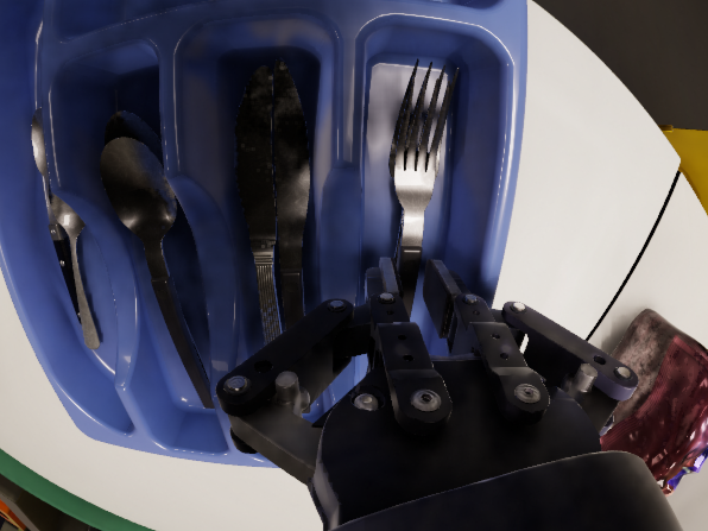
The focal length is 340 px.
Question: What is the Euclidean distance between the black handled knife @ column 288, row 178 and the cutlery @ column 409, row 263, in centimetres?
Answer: About 7 cm

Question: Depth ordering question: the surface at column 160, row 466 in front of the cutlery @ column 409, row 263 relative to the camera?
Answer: No

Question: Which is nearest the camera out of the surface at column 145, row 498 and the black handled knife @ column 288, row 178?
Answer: The black handled knife @ column 288, row 178

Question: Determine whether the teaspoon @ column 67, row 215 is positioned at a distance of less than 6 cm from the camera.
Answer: No

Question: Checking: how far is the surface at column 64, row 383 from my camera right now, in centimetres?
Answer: About 16 cm

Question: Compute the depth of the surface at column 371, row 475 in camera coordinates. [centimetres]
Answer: About 6 cm

